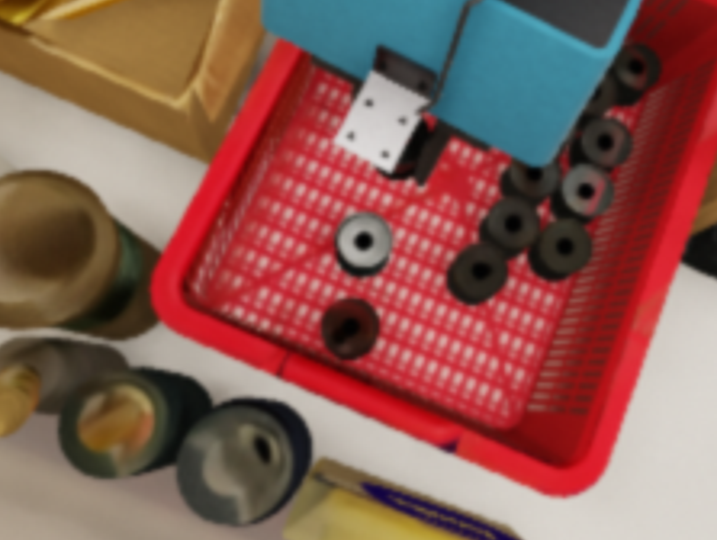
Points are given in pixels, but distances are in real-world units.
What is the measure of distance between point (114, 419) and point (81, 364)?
0.051 m

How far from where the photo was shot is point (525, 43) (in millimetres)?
310

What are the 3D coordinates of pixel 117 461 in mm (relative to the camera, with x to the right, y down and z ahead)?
(-92, 73, 382)

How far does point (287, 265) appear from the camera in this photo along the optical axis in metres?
0.506

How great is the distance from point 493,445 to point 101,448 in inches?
6.35

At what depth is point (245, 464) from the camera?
37.6 centimetres

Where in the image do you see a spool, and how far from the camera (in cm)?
[638, 59], 49.3 cm

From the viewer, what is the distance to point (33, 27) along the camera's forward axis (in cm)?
50.5

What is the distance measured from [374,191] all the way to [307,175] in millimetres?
39

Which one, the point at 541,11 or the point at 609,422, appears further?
the point at 609,422

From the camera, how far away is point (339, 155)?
20.28 inches

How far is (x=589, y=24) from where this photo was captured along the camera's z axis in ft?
0.996

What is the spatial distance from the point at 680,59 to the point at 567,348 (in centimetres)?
18.1

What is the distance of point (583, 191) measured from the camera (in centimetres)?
49.8

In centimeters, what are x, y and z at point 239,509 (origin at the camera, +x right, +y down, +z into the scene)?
(-4.4, 9.2, 37.8)

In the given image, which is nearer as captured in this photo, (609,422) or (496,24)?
(496,24)

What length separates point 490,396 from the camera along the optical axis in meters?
0.496

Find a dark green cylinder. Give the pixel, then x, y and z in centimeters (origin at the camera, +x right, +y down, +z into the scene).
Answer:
(162, 416), at (-7.7, 5.7, 38.9)

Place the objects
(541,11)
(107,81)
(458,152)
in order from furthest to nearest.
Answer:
1. (458,152)
2. (107,81)
3. (541,11)
